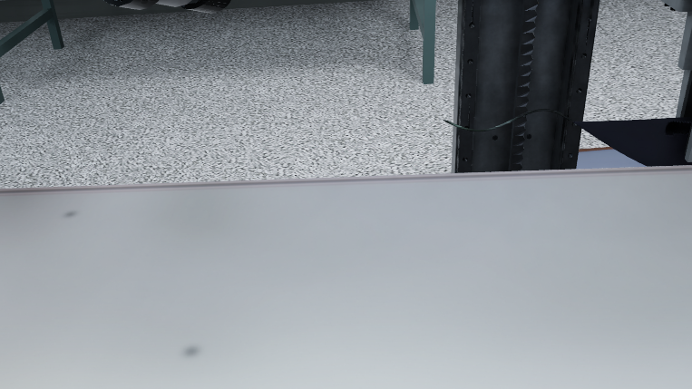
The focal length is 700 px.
How far is point (337,150) from me, looking through this camera?
a: 1489.8cm b: 225.4cm c: 423.0cm d: 793.8cm
Answer:
b
Is point (566,210) in excess of 44cm from the lens?
a: Yes b: No
Answer:
b
What's nearer the camera in this picture, point (12,310) or point (517,160)?
a: point (517,160) b: point (12,310)
Answer:
b
I'd like the distance from the camera to point (443,324).
a: 10.1cm b: 14.4cm c: 20.5cm d: 7.1cm
Answer:
c
How far is point (500,338) from where the picture was taken?
a: 9.1cm b: 13.5cm c: 29.5cm d: 19.9cm
Answer:
d
Camera distance of point (112,309)?
a: 44.1cm b: 21.5cm
Answer:
b
how far point (112,309) from point (500,338)
a: 11.7cm b: 5.7cm c: 8.1cm
Answer:
a
